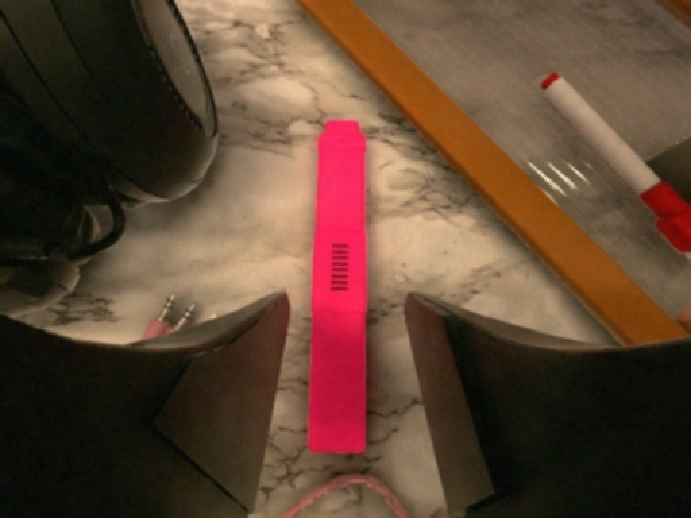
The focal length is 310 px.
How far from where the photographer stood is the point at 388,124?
7.13 inches

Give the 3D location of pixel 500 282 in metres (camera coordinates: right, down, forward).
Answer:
(0.080, 0.012, 0.161)

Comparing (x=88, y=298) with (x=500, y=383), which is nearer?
(x=500, y=383)

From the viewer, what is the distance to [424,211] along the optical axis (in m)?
0.169

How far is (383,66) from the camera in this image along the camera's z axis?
0.539 feet

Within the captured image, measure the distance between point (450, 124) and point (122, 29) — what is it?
0.134 m

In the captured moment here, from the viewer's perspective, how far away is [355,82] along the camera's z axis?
0.187 meters

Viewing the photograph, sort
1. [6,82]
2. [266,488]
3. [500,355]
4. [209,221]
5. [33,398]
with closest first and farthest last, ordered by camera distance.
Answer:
[33,398] → [500,355] → [6,82] → [266,488] → [209,221]

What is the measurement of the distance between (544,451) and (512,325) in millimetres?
28

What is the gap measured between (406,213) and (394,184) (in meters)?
0.018

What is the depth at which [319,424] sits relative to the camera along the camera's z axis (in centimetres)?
13.5

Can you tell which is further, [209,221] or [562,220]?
[209,221]

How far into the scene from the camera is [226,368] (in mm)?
62

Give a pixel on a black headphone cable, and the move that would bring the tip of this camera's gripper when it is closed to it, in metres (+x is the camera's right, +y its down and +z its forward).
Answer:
(112, 205), offset (-0.080, -0.028, -0.016)

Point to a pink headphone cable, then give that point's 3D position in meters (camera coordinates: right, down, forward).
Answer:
(386, 497), at (0.018, 0.102, 0.134)

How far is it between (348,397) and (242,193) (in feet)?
0.383

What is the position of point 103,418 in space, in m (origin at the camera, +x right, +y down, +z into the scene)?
(-0.025, 0.017, 0.032)

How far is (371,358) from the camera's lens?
15.1 cm

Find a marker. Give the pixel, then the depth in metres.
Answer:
(595, 127), 0.150 metres

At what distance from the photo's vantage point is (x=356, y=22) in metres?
0.169
